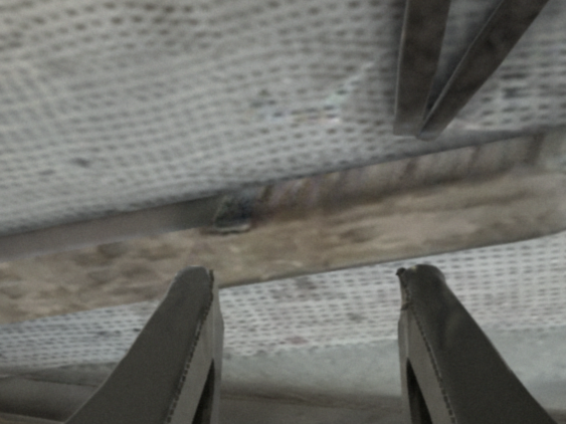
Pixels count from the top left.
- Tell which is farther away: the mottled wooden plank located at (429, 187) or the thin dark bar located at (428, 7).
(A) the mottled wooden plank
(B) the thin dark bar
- A
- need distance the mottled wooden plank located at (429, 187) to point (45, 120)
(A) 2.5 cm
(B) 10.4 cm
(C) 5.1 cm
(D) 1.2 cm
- B
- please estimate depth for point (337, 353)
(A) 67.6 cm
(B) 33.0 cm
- B
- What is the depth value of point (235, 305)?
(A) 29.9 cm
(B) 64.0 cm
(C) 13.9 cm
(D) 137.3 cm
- A
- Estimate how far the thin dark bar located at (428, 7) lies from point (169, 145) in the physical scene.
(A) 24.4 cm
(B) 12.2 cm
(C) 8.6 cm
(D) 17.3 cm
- C
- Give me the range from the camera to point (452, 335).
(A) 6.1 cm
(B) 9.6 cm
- B
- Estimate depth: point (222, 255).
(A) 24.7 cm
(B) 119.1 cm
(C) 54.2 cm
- A
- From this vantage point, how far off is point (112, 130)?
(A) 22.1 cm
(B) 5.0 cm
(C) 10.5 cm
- A
